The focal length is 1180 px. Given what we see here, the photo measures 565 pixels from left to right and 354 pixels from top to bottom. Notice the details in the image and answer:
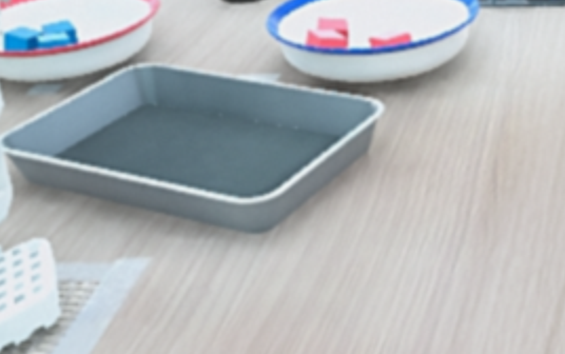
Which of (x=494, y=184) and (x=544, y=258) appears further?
(x=494, y=184)

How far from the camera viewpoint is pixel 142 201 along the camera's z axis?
64.4 cm

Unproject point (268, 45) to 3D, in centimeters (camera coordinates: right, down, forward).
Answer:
(-0.9, -9.5, 86.0)

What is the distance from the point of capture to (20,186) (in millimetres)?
696

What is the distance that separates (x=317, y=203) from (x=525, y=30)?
276 millimetres

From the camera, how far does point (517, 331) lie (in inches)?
19.88

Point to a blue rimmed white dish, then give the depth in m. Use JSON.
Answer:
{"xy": [365, 5], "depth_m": 0.849}

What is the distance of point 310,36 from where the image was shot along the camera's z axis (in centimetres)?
78.4

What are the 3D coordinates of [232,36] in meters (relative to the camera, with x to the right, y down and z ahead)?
(-0.036, -0.103, 0.885)

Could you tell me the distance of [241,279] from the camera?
57.3 cm

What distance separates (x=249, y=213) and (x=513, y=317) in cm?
15.1

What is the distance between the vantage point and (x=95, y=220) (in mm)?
647

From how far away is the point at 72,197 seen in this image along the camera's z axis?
675 millimetres

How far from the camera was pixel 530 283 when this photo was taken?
21.17 inches

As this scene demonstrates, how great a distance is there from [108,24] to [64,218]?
288 mm

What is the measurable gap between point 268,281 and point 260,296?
0.043 ft

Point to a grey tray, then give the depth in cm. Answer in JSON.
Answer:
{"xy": [138, 83], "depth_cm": 77.6}
